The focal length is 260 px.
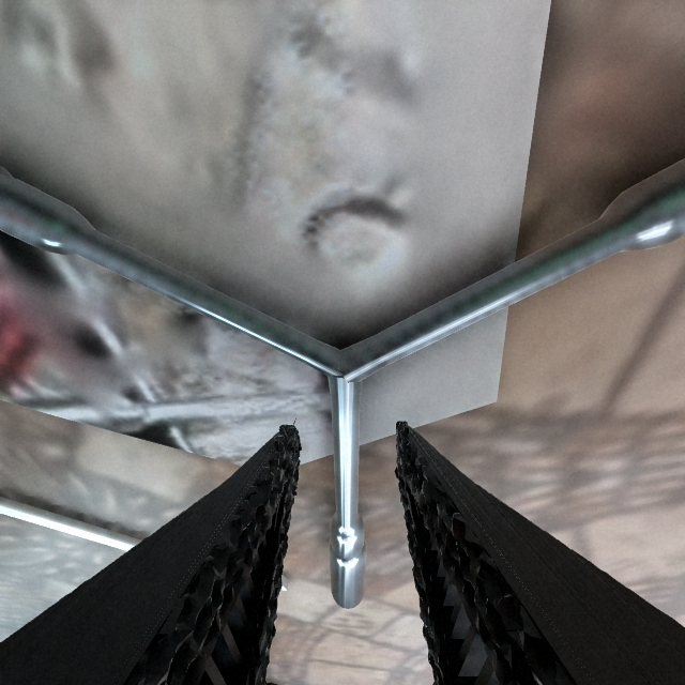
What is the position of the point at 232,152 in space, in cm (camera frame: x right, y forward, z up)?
(-3.2, 7.5, 5.5)

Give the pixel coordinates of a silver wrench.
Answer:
[57,520]

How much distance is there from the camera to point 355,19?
0.063 meters

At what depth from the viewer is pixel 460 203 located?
8.0 cm

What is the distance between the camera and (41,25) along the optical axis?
6.4 cm

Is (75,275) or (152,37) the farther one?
(75,275)

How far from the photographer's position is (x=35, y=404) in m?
0.117

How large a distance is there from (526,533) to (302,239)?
8.8 centimetres

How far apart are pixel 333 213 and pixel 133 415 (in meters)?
0.124

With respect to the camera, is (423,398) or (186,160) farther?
(423,398)

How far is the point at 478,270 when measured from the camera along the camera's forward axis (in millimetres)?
88

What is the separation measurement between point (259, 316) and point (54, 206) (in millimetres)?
61

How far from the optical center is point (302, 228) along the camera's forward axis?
84 mm

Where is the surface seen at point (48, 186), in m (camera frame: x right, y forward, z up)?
(-0.090, 0.080, 0.047)

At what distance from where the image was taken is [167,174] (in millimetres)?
78

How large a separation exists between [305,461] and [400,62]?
0.150m

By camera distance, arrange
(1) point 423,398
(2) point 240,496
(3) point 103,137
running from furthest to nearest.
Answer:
(1) point 423,398, (3) point 103,137, (2) point 240,496

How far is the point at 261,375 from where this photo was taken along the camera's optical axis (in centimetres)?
10.8
